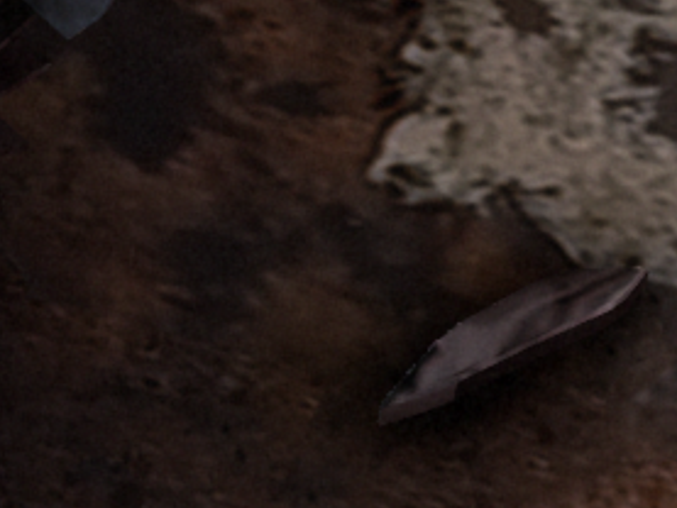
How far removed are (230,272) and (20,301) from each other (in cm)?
4.4

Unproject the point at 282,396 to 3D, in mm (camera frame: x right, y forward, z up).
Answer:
(-11, 859, -29)

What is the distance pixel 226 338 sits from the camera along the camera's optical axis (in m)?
0.87

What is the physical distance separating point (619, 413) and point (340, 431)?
58 mm

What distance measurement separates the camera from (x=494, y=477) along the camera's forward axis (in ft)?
2.80

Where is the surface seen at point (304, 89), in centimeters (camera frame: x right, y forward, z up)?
(-0.7, 90.5, 3.5)

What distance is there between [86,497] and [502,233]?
110mm

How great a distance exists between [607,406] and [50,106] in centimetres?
13.6

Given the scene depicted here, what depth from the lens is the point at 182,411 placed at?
855 mm

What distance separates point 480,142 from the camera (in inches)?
35.46

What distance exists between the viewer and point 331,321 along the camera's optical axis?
2.858ft

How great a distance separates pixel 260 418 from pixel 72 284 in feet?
0.16

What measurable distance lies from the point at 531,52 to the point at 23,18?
176 mm

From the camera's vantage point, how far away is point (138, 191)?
88.5 cm

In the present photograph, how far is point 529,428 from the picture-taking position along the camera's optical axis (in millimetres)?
861

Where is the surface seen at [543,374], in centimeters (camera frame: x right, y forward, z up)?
(4.2, 86.8, -2.5)

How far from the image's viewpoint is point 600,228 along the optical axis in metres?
0.89

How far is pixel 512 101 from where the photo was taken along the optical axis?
0.91 meters
